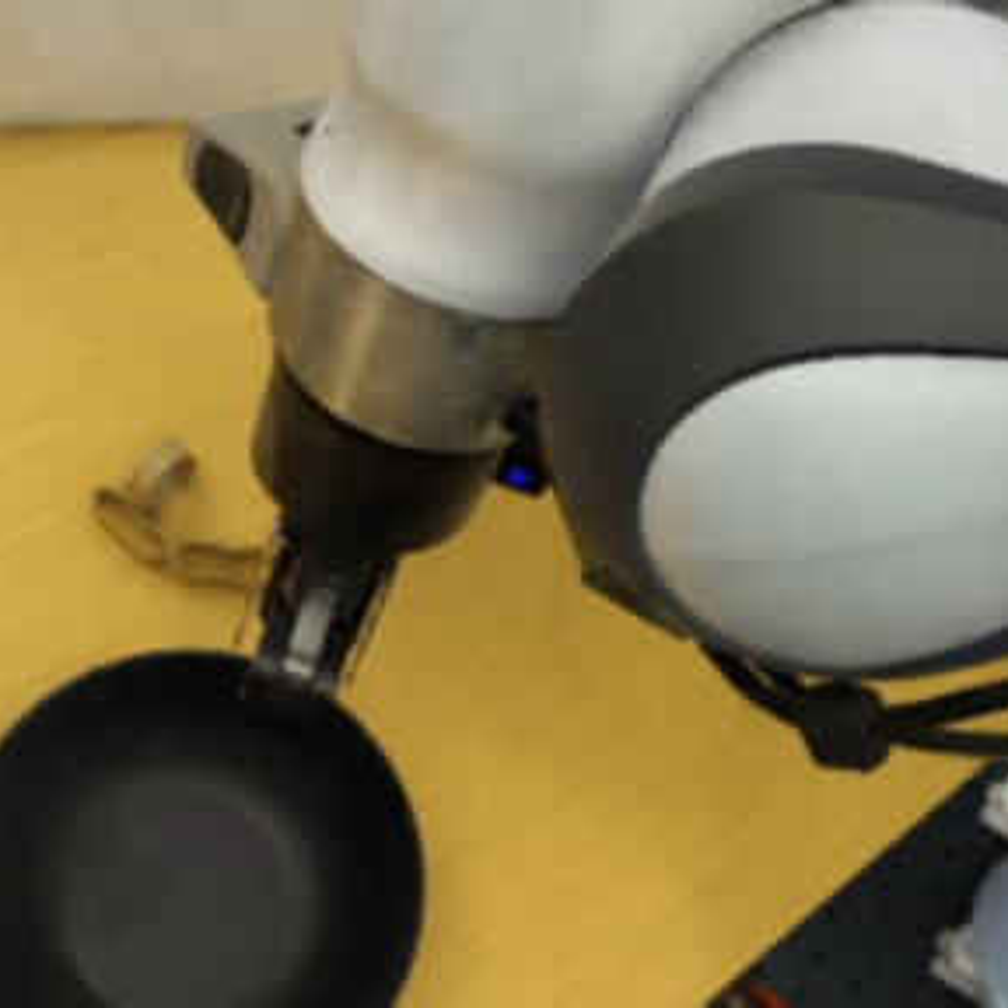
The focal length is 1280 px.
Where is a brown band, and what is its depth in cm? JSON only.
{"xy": [166, 481], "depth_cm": 60.0}
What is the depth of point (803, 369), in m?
0.189
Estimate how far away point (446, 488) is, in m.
0.365
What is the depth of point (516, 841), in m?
0.560
